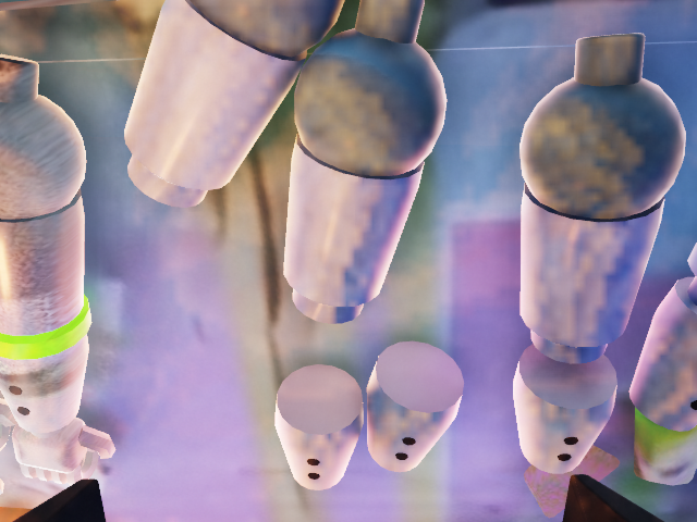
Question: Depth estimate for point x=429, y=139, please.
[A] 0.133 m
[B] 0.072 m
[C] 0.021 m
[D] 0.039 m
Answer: A

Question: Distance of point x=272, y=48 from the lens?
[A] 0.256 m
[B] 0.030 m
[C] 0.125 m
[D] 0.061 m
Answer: C

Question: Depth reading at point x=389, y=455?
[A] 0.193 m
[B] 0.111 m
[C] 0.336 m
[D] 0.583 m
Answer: A

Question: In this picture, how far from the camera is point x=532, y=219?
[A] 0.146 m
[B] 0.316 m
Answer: A

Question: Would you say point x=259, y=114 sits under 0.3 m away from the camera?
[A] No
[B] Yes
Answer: B

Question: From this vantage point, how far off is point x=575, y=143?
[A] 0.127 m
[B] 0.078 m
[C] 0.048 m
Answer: A

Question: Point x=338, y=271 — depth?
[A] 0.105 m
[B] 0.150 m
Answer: B

